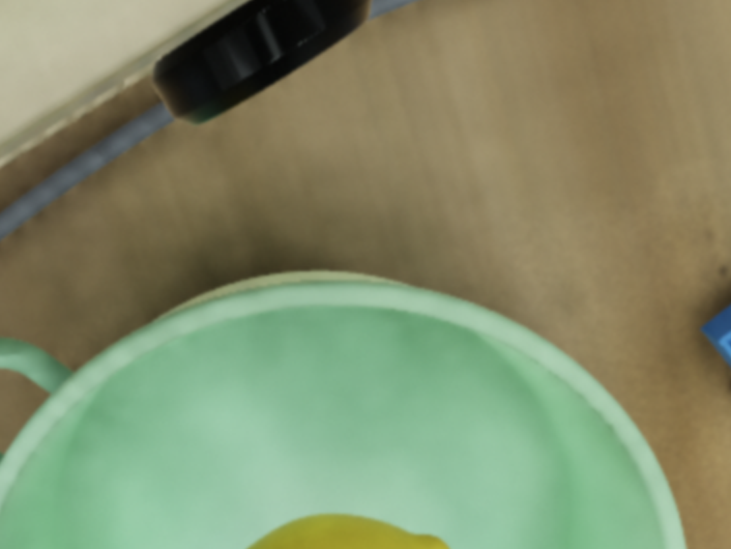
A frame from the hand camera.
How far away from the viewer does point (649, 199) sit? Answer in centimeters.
23.4 centimeters
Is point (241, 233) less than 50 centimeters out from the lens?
yes
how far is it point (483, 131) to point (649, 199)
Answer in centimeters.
4.6 centimeters
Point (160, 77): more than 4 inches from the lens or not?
yes
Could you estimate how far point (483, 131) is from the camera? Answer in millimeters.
224 millimeters
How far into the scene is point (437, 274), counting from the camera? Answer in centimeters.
23.2 centimeters
